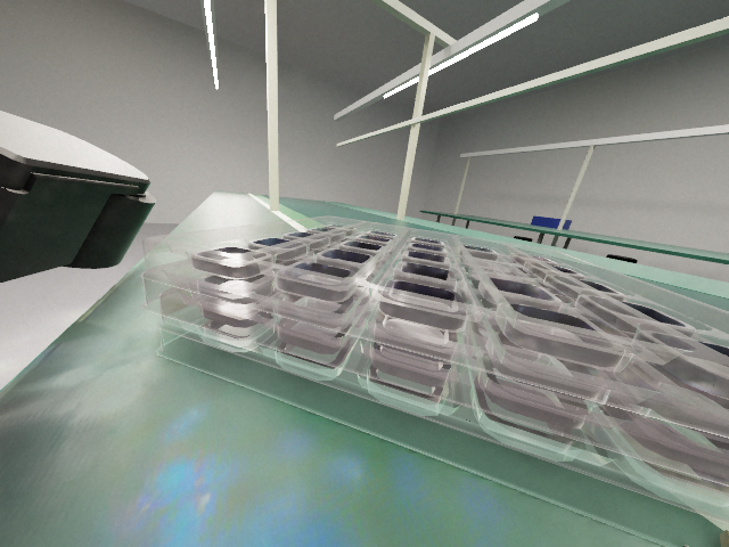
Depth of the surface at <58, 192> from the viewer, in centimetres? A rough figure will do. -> 15 cm.
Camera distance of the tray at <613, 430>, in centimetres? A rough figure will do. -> 9 cm.
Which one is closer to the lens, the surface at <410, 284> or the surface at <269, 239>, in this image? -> The surface at <410, 284>.
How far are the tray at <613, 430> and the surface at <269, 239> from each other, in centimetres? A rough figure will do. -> 27 cm.
